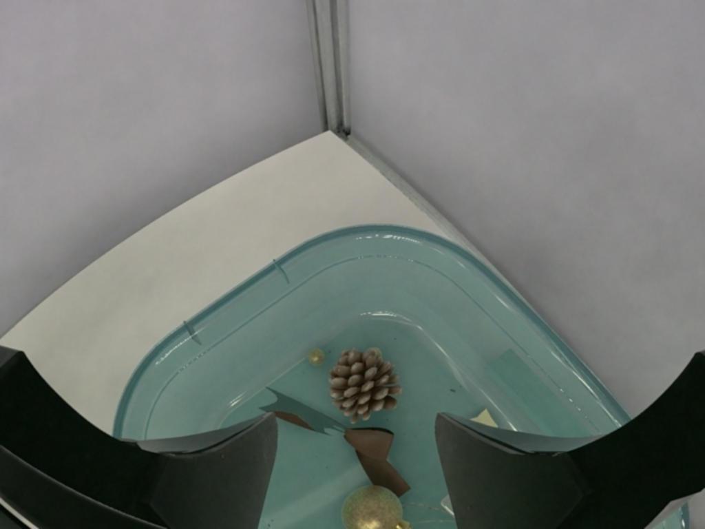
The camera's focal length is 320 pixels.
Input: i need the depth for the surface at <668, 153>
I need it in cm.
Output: I'd say 11.1 centimetres.
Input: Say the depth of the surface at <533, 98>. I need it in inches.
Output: Maybe 6.9 inches.
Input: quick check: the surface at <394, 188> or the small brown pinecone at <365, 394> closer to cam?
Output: Pretty sure it's the small brown pinecone at <365, 394>.
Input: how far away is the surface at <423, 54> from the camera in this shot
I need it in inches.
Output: Looks like 9.2 inches.
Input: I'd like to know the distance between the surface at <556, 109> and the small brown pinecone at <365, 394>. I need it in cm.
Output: About 22.3 centimetres, straight-line.
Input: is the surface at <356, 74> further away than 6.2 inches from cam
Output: Yes
